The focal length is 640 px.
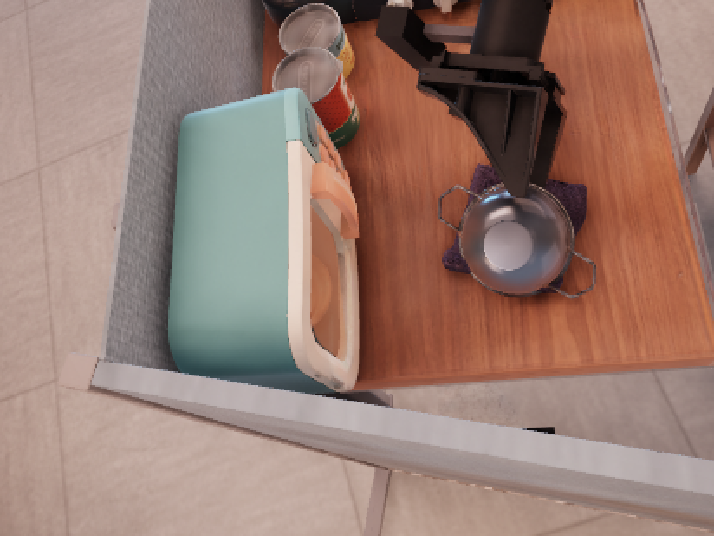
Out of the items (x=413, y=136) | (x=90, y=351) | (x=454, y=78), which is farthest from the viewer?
(x=90, y=351)

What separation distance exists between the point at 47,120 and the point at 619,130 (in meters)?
1.669

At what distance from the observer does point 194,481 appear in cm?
131.7

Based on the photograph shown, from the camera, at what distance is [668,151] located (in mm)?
557

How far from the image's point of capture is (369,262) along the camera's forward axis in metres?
0.594

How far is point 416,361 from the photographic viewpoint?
0.550 meters

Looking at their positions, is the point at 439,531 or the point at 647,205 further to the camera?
the point at 439,531

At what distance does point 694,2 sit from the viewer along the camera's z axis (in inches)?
55.23

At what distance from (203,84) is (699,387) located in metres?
1.013

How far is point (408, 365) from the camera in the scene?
1.809 ft

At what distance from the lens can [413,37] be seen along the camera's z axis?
52.8 cm

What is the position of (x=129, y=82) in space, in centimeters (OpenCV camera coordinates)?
(-63.0, -51.3, 176.2)

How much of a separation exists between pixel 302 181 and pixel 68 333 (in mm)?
1260

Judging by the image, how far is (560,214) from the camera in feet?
1.678

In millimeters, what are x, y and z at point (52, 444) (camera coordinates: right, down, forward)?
(-677, 393, 1431)

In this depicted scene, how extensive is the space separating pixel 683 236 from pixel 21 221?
1.638 metres
